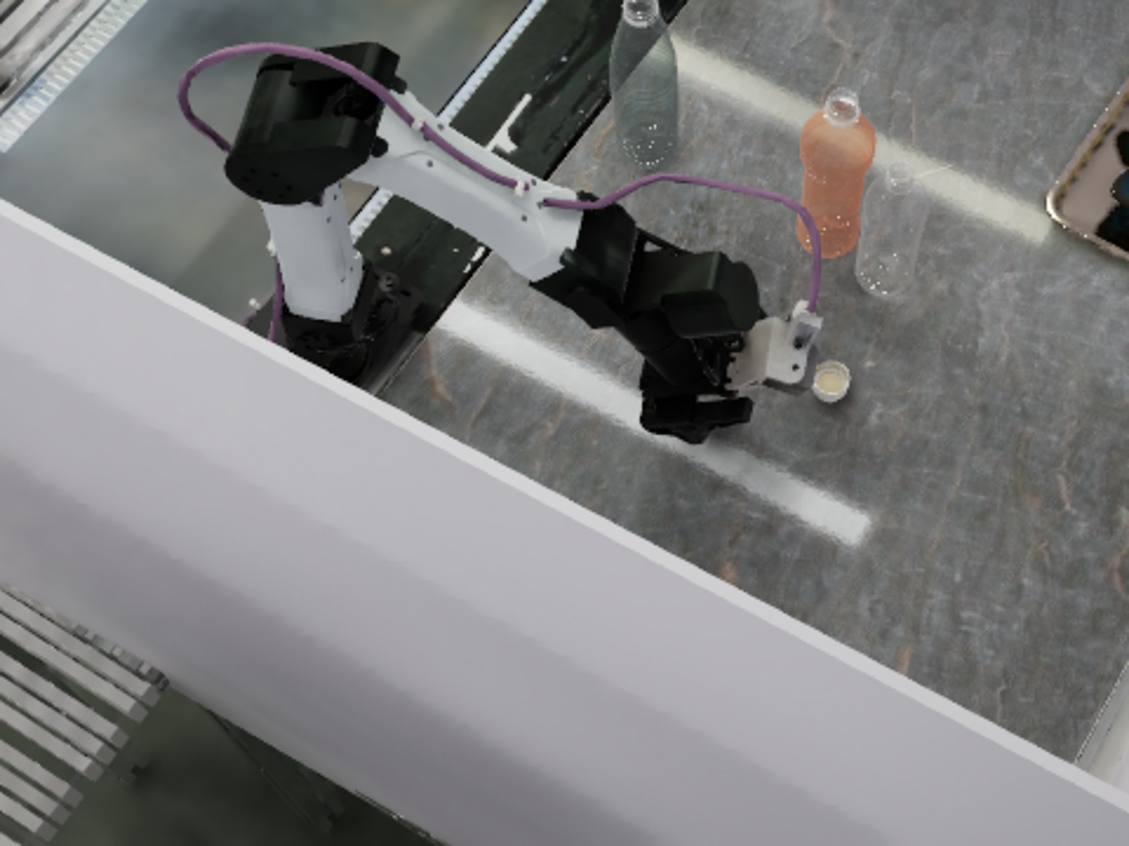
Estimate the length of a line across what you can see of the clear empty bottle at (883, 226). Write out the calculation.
Real size ~ 5.5 cm
Endpoints: (861, 223), (921, 232)
Size in the image = sqrt((921 - 861)**2 + (232 - 223)**2) = 61 px
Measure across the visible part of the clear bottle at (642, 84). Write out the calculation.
Real size ~ 6.5 cm
Endpoints: (609, 84), (679, 84)
Size in the image = 679 - 609 = 70 px
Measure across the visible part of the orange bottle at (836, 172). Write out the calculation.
Real size ~ 5.4 cm
Endpoints: (804, 172), (864, 172)
Size in the image = 864 - 804 = 60 px
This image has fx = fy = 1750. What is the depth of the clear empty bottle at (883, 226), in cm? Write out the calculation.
Distance from the camera = focal length * real size / size in the image = 1750 * 5.5 / 61 = 157.8 cm
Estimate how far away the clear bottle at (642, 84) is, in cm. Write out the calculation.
Distance from the camera = focal length * real size / size in the image = 1750 * 6.5 / 70 = 162.5 cm
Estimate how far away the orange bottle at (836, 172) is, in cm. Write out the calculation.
Distance from the camera = focal length * real size / size in the image = 1750 * 5.4 / 60 = 157.5 cm
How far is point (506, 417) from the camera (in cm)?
160.6
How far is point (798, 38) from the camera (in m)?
1.794
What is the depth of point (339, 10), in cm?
180.7
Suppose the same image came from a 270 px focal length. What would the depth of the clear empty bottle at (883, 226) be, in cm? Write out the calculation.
Distance from the camera = focal length * real size / size in the image = 270 * 5.5 / 61 = 24.3 cm
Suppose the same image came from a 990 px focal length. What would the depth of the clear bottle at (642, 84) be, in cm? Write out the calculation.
Distance from the camera = focal length * real size / size in the image = 990 * 6.5 / 70 = 91.9 cm
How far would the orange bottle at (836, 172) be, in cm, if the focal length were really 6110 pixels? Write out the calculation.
Distance from the camera = focal length * real size / size in the image = 6110 * 5.4 / 60 = 549.9 cm
